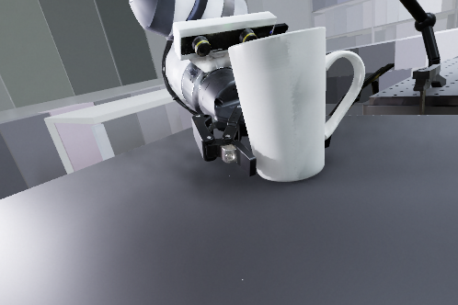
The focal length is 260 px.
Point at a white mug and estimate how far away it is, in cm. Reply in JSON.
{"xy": [271, 64], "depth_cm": 20.4}
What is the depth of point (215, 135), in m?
0.46
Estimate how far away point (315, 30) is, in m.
0.20
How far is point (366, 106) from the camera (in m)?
0.51
